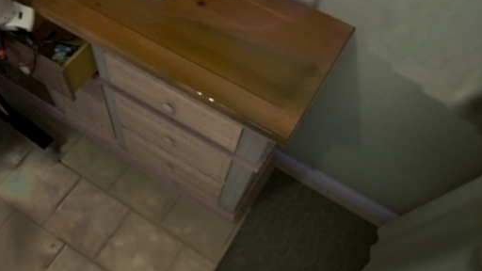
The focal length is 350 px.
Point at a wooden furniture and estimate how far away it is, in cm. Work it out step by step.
Location: (133, 142)
Edges: (124, 138), (221, 194)
Span in the image = sqrt((221 - 124)^2 + (194 - 138)^2) = 112 px
Actual span: about 51.2 cm
Depth = focal length * actual span / span in the image = 350 * 51.2 / 112 = 160.0 cm
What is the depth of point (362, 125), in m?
1.399
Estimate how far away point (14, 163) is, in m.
1.825
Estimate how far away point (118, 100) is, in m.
1.341
